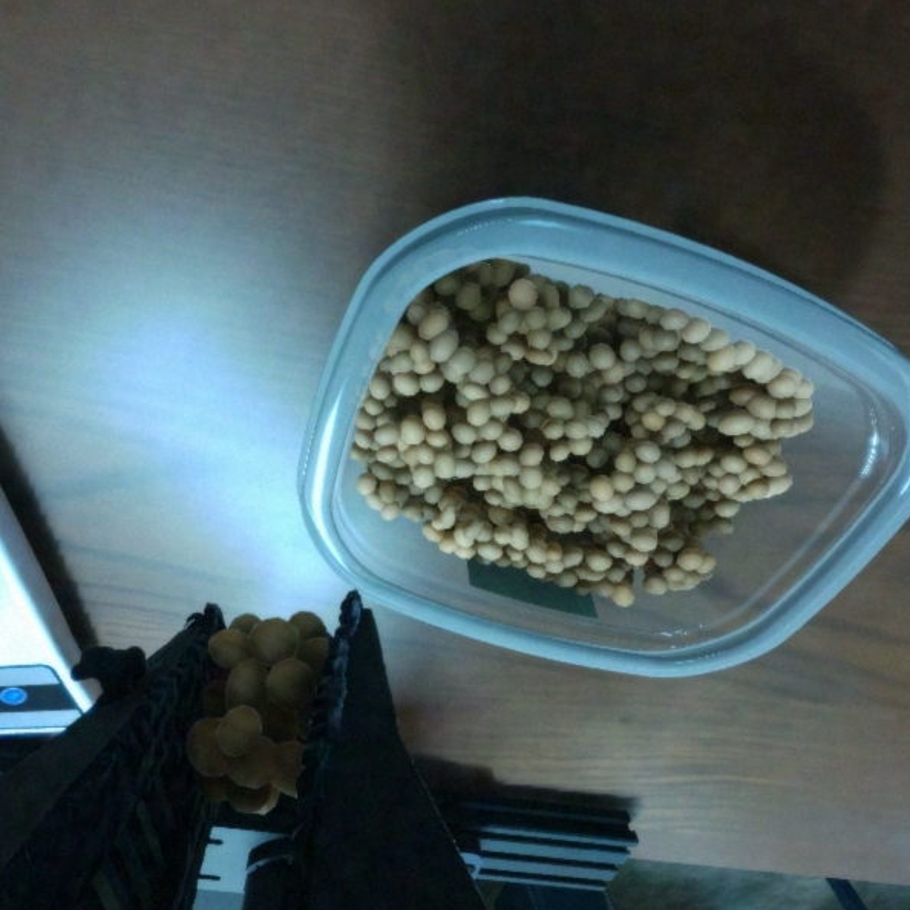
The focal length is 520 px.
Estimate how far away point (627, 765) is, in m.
0.32
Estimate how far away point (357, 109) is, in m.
0.16
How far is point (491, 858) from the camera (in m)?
0.33
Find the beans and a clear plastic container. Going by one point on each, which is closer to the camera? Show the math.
Beans: pixel (679, 353), depth ~ 16.3 cm
Clear plastic container: pixel (887, 461), depth ~ 14.0 cm
Depths: 14.0 < 16.3
Closer: clear plastic container
